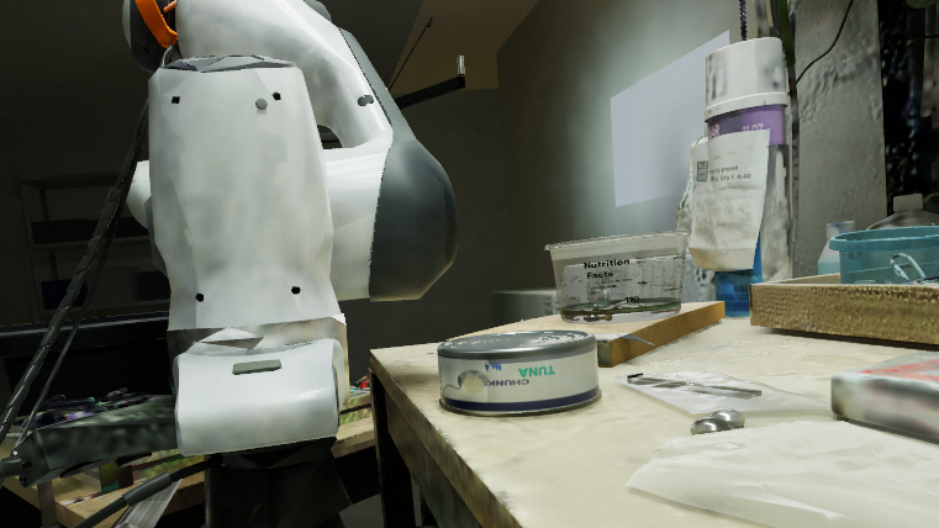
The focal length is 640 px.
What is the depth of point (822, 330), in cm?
45.9
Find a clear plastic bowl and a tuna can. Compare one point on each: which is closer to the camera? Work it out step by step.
Clear plastic bowl: at (645, 268), depth ≈ 48.6 cm
Tuna can: at (473, 365), depth ≈ 31.8 cm
Comparison: 31.8 < 48.6
Closer: tuna can
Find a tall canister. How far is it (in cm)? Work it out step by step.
Position in the image: (747, 226)
Edges: (740, 108), (740, 319)
Apparent span = 319 − 108 = 211 px
Actual span ≈ 19.6 cm
Depth = focal length × actual span ÷ apparent span = 640 × 19.6 ÷ 211 = 59.5 cm
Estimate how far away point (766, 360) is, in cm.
40.3
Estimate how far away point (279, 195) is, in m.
0.289
